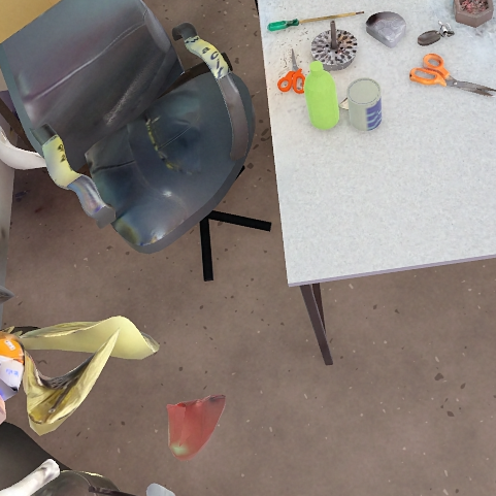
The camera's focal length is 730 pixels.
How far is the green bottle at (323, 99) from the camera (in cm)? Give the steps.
True size ≈ 8.0 cm
Opposite edges: (306, 103), (337, 97)
Size in pixels = √((337 - 306)² + (103 - 97)²) = 32 px
Distance = focal length · true size / size in pixels = 730 · 8.0 / 32 = 182.5 cm
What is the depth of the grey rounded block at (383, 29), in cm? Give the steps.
True size ≈ 9.5 cm
Opposite edges: (377, 40), (395, 13)
Size in pixels = √((395 - 377)² + (40 - 13)²) = 32 px
Distance = focal length · true size / size in pixels = 730 · 9.5 / 32 = 216.7 cm
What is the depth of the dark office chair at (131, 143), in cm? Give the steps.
True size ≈ 60.7 cm
Opposite edges: (68, 189), (233, 70)
Size in pixels = √((233 - 68)² + (189 - 70)²) = 203 px
Distance = focal length · true size / size in pixels = 730 · 60.7 / 203 = 218.3 cm
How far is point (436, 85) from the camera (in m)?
1.966
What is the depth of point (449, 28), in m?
2.053
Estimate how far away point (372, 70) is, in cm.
202.5
